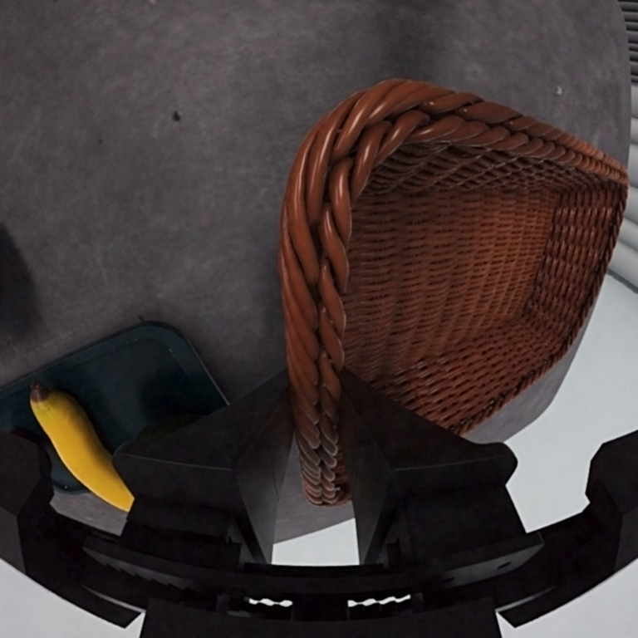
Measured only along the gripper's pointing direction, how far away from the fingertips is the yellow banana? About 0.5 inches.
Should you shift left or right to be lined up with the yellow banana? Pretty sure it's left.
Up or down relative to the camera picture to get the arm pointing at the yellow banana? The answer is down.
